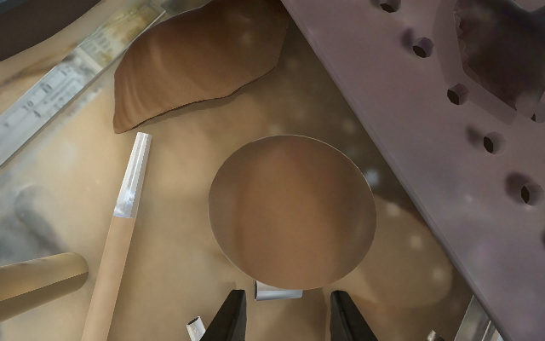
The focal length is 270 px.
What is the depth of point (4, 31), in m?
0.115
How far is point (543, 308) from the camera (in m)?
0.064
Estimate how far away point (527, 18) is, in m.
0.066
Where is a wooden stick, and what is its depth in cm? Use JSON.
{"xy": [136, 169], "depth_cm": 10.8}
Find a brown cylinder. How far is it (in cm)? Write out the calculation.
Pixel: (283, 199)
Endpoints: (207, 212), (376, 212)
Size in the image = 376 - 207 = 169 px
Physical size ~ 4.2 cm
Distance = focal length * physical size / size in the image = 270 * 4.2 / 169 = 6.7 cm
